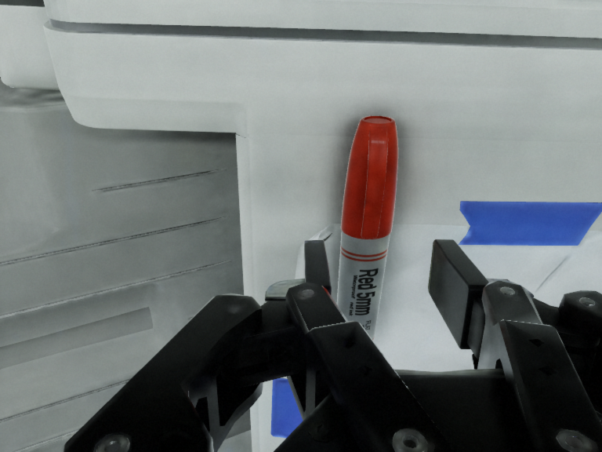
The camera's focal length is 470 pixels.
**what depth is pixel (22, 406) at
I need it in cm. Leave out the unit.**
33.5

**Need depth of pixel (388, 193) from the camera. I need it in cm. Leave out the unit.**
19.0

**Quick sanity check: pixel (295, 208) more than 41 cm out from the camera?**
no

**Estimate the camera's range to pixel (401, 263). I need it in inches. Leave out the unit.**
9.1

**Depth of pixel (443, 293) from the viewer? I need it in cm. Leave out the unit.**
15.7

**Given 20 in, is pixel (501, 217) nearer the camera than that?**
yes

